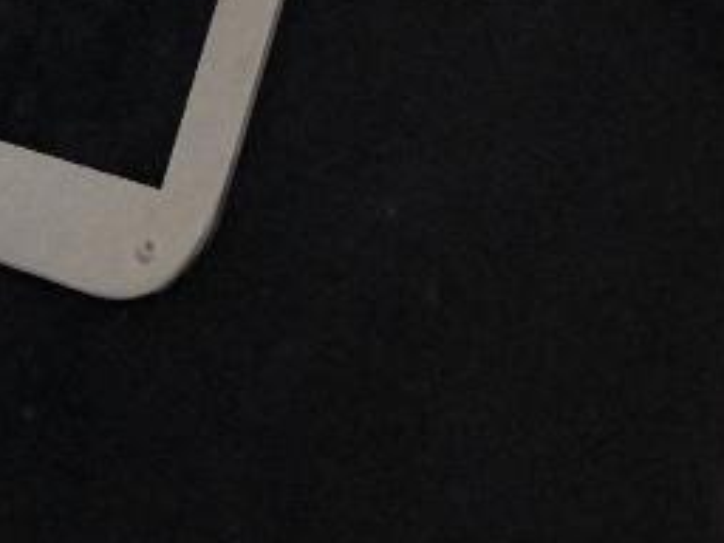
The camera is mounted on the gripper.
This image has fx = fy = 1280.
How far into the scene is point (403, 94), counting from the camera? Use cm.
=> approximately 31.7 centimetres
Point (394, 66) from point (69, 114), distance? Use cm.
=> approximately 9.1 centimetres
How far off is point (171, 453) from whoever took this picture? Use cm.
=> approximately 32.7 centimetres
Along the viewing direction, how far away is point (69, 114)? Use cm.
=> approximately 34.5 centimetres
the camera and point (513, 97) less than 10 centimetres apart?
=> no
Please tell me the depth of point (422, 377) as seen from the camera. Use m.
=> approximately 0.309 metres
